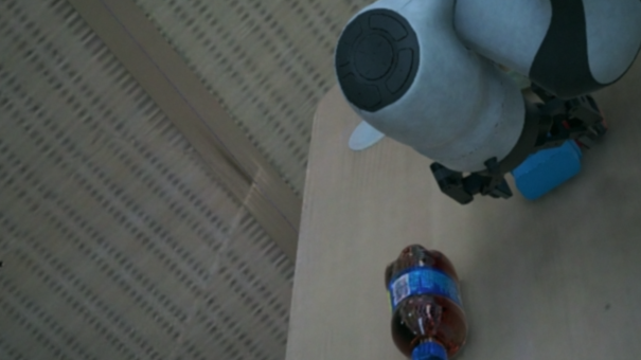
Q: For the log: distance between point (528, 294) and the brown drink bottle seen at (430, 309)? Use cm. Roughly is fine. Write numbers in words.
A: nine centimetres
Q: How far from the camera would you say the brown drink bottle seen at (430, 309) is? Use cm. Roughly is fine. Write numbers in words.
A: one hundred thirty-one centimetres
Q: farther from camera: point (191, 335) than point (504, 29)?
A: yep
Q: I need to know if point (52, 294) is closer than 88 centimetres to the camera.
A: nope
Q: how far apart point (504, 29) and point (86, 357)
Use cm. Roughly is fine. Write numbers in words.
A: one hundred twenty-two centimetres
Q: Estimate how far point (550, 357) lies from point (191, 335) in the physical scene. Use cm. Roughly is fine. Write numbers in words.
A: one hundred one centimetres
